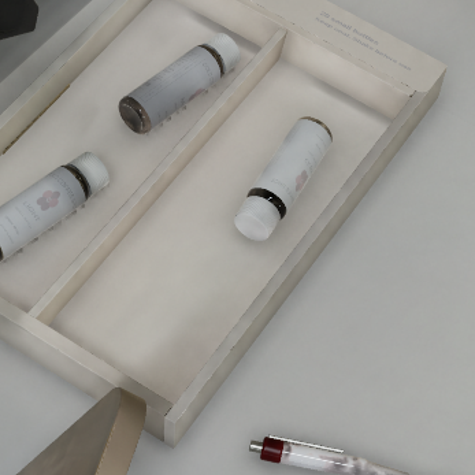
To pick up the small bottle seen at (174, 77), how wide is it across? Close to 2.4 cm.
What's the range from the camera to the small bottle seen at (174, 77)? That's 81.5 cm.
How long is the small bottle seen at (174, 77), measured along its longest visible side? My estimate is 6.6 cm.
